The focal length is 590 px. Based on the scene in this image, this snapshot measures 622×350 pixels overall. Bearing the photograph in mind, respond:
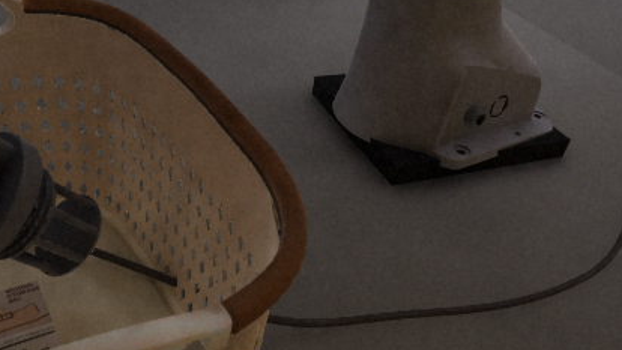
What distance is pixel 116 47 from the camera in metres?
0.364

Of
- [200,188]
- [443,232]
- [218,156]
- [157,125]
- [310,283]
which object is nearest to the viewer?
[218,156]

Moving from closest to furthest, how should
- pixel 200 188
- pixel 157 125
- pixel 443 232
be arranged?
pixel 200 188 → pixel 157 125 → pixel 443 232

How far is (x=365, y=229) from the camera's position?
0.467 meters

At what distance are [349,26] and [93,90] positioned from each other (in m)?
0.495

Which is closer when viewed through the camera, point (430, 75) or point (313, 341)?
point (313, 341)

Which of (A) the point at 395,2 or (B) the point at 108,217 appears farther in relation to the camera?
(A) the point at 395,2

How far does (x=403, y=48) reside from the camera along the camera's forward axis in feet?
1.644

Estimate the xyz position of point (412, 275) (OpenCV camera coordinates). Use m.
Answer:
(0.074, 0.074, 0.430)

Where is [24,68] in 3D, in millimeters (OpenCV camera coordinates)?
(-183, -68, 378)

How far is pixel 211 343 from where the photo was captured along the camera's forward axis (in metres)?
0.176

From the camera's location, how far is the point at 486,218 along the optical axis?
500 millimetres

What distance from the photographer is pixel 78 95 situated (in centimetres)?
39.5

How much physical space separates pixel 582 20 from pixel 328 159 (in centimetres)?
65.5

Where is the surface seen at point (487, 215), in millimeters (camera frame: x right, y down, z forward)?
(150, 35, 504)

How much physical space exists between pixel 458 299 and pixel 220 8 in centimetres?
55.4

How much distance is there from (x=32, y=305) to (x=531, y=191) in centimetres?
42.2

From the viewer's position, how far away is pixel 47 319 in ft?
1.120

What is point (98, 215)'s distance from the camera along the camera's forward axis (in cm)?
31.3

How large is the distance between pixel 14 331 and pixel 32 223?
9.5 cm

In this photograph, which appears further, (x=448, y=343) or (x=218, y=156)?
(x=448, y=343)

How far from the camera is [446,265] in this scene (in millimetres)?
445

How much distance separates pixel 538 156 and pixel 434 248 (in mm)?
193
